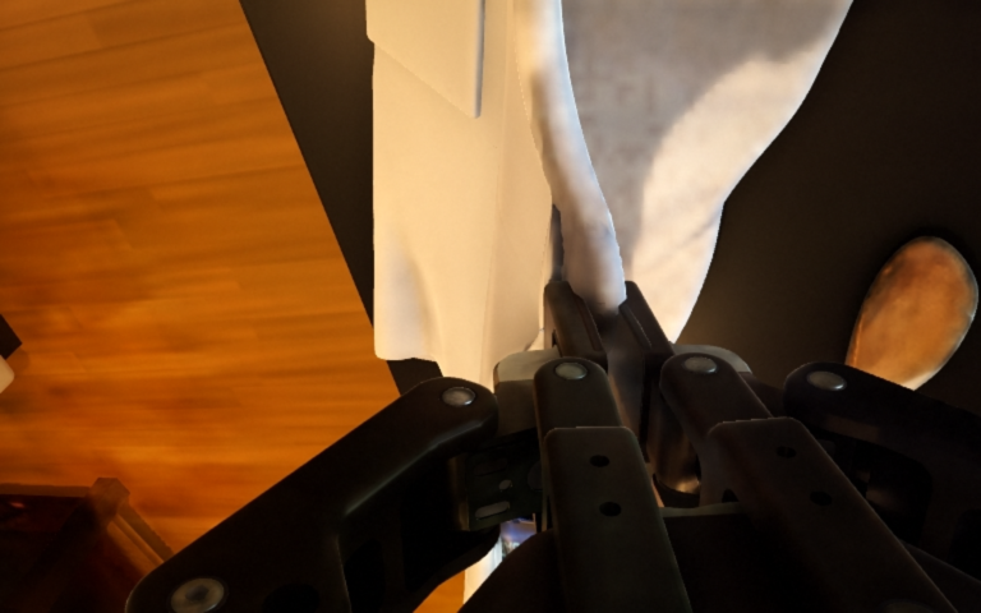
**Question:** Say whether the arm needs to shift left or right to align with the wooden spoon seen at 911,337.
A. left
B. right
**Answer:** B. right

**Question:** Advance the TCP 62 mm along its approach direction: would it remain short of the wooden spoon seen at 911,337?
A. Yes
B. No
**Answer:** A. Yes

